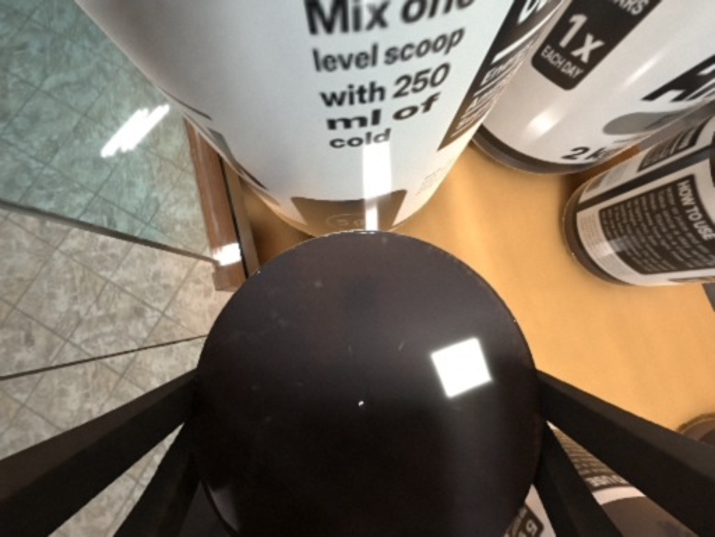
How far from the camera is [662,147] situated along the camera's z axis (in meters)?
0.144

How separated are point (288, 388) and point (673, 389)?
288 mm

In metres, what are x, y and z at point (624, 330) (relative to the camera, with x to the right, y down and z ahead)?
(0.205, 0.048, 0.195)

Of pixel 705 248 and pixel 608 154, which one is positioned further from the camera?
pixel 608 154

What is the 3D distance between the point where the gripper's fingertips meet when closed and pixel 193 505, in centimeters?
135.1

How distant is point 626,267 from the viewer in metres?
0.169

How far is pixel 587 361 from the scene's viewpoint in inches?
7.58

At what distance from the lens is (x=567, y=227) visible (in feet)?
0.646

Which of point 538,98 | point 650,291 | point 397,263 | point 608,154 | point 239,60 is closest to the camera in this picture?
point 239,60

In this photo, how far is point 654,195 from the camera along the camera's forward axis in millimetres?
139

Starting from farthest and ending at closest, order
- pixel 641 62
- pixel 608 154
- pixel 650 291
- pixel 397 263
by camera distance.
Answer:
pixel 650 291 > pixel 608 154 > pixel 641 62 > pixel 397 263

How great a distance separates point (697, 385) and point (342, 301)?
11.60 inches

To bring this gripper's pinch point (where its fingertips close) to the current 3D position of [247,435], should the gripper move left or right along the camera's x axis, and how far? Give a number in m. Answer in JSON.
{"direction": "left", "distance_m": 0.030}

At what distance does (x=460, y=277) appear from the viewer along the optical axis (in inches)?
2.76

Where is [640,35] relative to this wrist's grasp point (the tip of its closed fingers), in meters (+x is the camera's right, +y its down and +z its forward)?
(0.113, -0.130, 0.019)

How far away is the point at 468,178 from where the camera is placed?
212 millimetres

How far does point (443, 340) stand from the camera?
0.068 meters

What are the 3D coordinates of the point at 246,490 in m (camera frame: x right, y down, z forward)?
(-0.027, 0.055, 0.063)

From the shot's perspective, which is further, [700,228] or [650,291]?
[650,291]

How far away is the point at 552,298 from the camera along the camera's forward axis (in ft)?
0.652

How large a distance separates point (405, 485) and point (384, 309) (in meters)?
0.043

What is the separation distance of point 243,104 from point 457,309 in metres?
0.075

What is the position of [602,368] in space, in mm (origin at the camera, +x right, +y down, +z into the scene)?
(185, 75, 192)

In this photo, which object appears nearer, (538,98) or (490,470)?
(490,470)

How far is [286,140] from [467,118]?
58mm

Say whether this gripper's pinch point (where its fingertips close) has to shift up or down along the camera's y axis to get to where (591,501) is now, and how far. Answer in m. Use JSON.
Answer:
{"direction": "down", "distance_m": 0.020}

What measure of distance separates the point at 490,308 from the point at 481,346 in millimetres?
10
